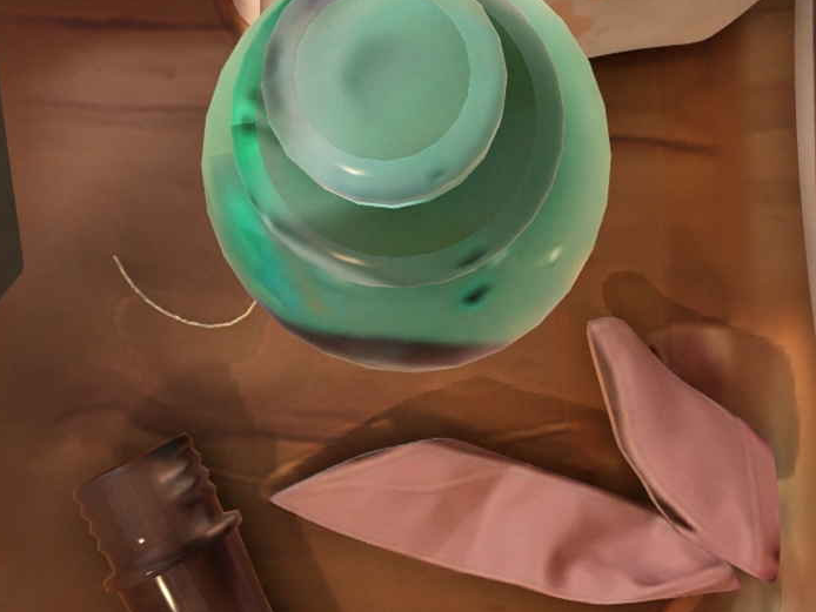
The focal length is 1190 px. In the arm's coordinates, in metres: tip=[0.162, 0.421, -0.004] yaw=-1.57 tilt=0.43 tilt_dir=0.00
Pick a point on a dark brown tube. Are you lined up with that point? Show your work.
Dark brown tube: pixel (178, 513)
Spot straight below the gripper: (445, 134)
Error right in the picture ≈ -0.057 m
Error up in the picture ≈ -0.064 m
Picture right, in the arm's axes = (cos(yaw), sin(yaw)) = (cos(-1.57), sin(-1.57)) = (0.001, -1.000)
Picture up, in the arm's axes = (-sin(yaw), cos(yaw)) = (1.000, 0.001)
Move = error right × picture right + error up × picture up = -0.057 × (0.001, -1.000) + (-0.064) × (1.000, 0.001) = (-0.064, 0.057) m
Goal = tip + move = (0.162, 0.421) + (-0.064, 0.057) = (0.098, 0.478) m
Distance to move = √((-0.064)² + 0.057²) = 0.086 m
Lined up (within 0.02 m)? 0.086 ≥ 0.02, so no
